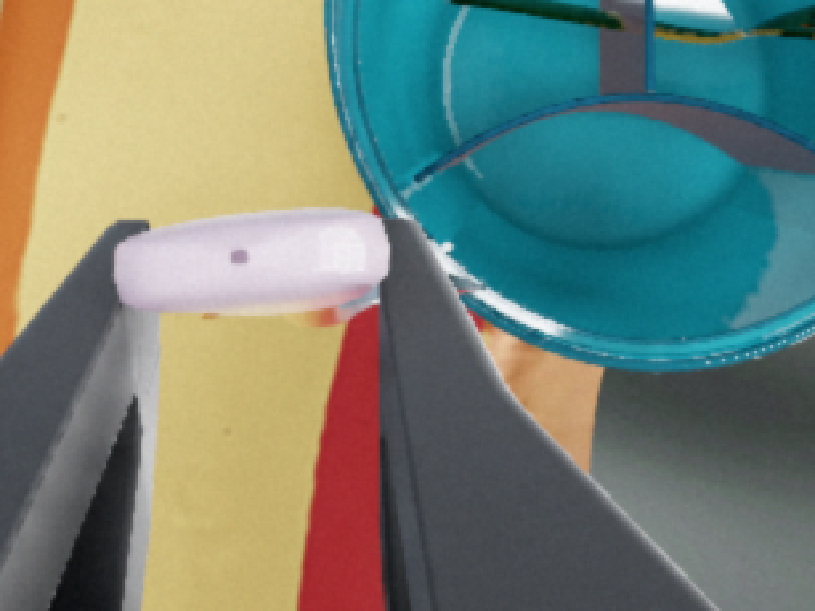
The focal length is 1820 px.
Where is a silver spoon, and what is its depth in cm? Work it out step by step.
Location: (314, 264)
Edge pixels: (114, 266), (386, 266)
Size in pixels = 386 - 114 = 272 px
Physical size ≈ 2.0 cm
Depth = focal length · physical size / size in pixels = 1820 · 2.0 / 272 = 13.4 cm
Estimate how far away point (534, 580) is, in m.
0.10
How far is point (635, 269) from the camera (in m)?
0.41
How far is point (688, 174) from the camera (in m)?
0.44
